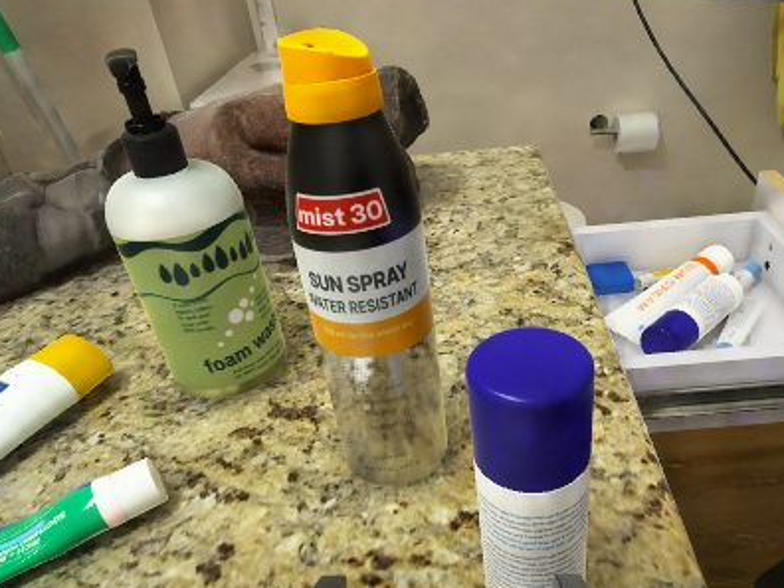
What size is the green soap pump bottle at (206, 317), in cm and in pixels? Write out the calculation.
True size ~ 12.6 cm
Opposite edges: (164, 176), (230, 397)
Apparent size = sqrt((230 - 164)**2 + (397 - 176)**2) = 231 px
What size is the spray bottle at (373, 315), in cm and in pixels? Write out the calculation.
True size ~ 19.2 cm
Opposite edges: (317, 29), (407, 482)
Apparent size = sqrt((407 - 317)**2 + (482 - 29)**2) = 462 px
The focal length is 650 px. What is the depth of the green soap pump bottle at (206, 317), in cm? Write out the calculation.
Depth = focal length * true size / apparent size = 650 * 12.6 / 231 = 35.5 cm
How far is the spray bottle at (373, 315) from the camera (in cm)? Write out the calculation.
Depth = focal length * true size / apparent size = 650 * 19.2 / 462 = 27.0 cm
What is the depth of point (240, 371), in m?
0.37
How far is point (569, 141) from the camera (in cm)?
182.1
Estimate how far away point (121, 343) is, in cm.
43.5
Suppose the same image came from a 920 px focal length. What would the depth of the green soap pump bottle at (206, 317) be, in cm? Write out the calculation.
Depth = focal length * true size / apparent size = 920 * 12.6 / 231 = 50.2 cm
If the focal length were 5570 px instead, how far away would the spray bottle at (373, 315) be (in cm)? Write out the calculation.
Depth = focal length * true size / apparent size = 5570 * 19.2 / 462 = 231.5 cm
